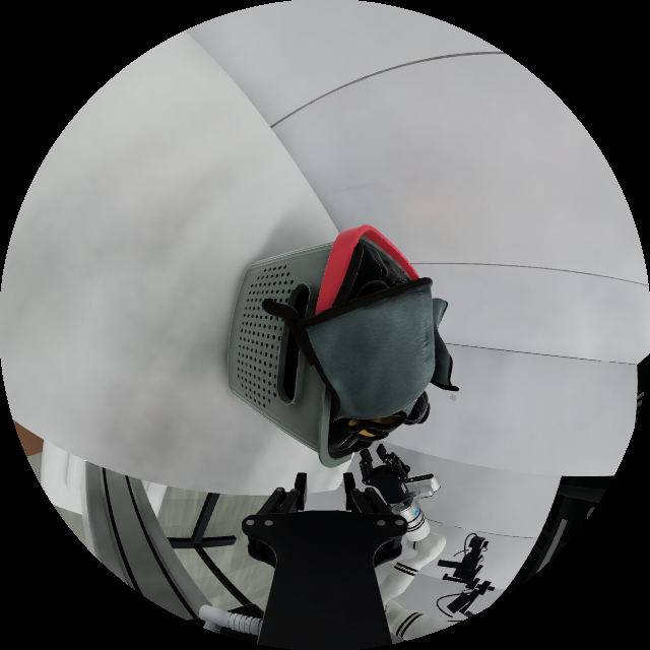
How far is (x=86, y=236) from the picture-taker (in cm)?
13.3

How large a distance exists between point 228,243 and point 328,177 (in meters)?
0.247

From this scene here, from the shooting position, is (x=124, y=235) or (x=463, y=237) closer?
(x=124, y=235)

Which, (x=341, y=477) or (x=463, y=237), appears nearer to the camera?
(x=463, y=237)

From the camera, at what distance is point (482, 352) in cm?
65.9

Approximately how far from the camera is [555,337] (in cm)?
42.6

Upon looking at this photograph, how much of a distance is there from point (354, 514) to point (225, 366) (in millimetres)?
273

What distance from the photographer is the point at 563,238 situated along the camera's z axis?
8.84 inches

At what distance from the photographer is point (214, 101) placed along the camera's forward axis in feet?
0.667

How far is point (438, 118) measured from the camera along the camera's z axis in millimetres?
200

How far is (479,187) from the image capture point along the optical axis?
26.3 centimetres

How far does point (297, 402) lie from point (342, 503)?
1478mm

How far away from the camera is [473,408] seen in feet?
1.979

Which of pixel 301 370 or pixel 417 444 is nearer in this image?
pixel 301 370

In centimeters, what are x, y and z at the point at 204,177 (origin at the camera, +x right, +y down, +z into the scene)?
(-17.1, -20.9, 23.9)

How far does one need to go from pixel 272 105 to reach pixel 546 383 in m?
1.053

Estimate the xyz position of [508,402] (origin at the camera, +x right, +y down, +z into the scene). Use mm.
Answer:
(607, 257, 540)
